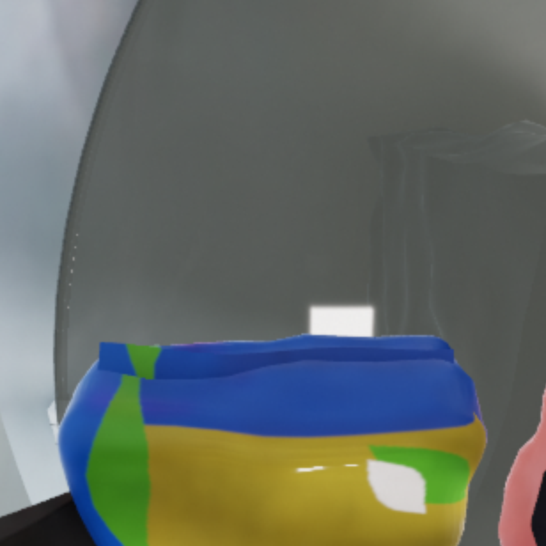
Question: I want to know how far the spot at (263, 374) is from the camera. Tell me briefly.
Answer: Somewhere near 7.9 centimeters.

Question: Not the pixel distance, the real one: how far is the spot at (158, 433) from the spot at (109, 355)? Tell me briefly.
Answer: About 2.1 centimeters, straight-line.

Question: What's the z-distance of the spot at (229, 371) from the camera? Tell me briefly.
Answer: Maybe 8.1 centimeters.

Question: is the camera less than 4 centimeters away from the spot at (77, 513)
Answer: No.

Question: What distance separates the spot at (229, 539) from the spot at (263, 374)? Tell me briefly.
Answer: Roughly 2.8 centimeters.

